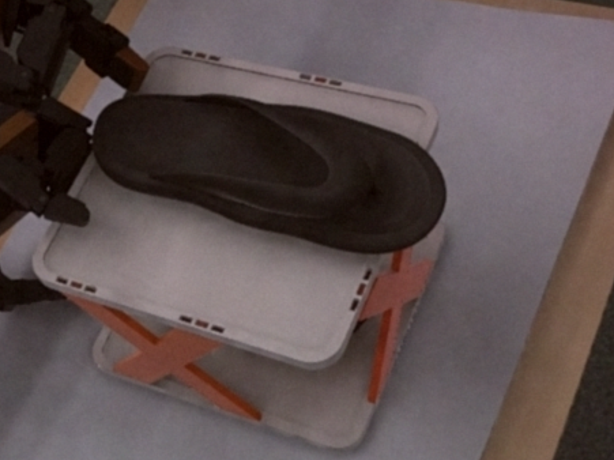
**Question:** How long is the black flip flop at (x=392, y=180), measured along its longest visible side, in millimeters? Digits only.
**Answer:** 284

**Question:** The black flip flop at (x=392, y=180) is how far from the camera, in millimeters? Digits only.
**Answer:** 818

